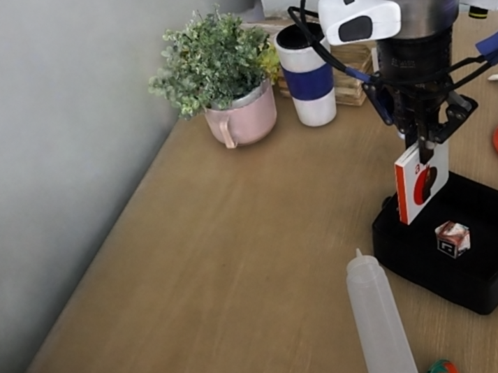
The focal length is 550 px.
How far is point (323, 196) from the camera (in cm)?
83.3
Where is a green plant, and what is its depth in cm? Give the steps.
Location: (223, 94)
Endpoints: (150, 85), (269, 44)
Span in the image = sqrt((269 - 150)**2 + (85 - 44)**2) = 126 px
True span ~ 19.7 cm
Distance = focal length * true span / span in the image = 550 * 19.7 / 126 = 86.0 cm
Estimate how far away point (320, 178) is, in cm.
86.3
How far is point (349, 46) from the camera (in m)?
1.03
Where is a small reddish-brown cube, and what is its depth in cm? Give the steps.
Location: (459, 236)
Endpoints: (450, 221), (456, 257)
Span in the image = sqrt((456 - 450)**2 + (257 - 221)**2) = 36 px
True span ~ 4.6 cm
Distance = focal length * true span / span in the image = 550 * 4.6 / 36 = 70.3 cm
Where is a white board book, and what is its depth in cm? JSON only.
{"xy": [425, 187], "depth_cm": 67.6}
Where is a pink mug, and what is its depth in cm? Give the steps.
Location: (227, 123)
Endpoints: (213, 134), (274, 103)
Span in the image = sqrt((274 - 213)**2 + (134 - 103)**2) = 68 px
True span ~ 11.7 cm
Distance = focal length * true span / span in the image = 550 * 11.7 / 68 = 94.6 cm
